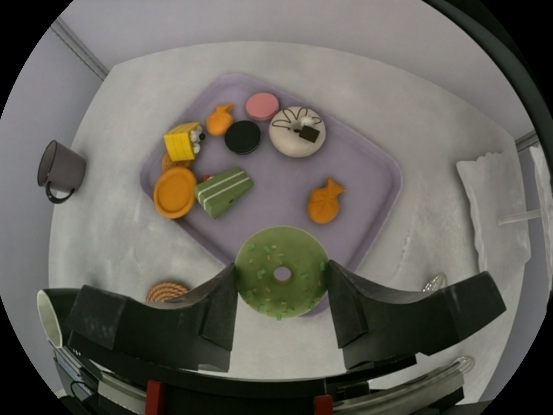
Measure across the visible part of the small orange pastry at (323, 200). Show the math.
Physical size ≈ 3.6 cm
Opposite edges: (312, 192), (338, 211)
Size in pixels = √((338 - 312)² + (211 - 192)²) = 32 px
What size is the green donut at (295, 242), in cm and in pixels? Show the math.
Physical size ≈ 6.2 cm
Opposite edges: (236, 273), (328, 273)
Size in pixels = 328 - 236 = 92 px
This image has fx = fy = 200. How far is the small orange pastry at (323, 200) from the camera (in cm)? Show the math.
Depth = focal length × physical size / size in pixels = 200 × 3.6 / 32 = 22.5 cm
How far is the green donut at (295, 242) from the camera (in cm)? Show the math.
Depth = focal length × physical size / size in pixels = 200 × 6.2 / 92 = 13.5 cm
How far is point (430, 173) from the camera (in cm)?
22.9
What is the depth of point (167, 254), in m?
0.229
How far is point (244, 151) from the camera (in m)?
0.232
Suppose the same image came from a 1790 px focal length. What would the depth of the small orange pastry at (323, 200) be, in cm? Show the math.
Depth = focal length × physical size / size in pixels = 1790 × 3.6 / 32 = 201.4 cm
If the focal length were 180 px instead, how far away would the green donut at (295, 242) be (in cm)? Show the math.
Depth = focal length × physical size / size in pixels = 180 × 6.2 / 92 = 12.1 cm
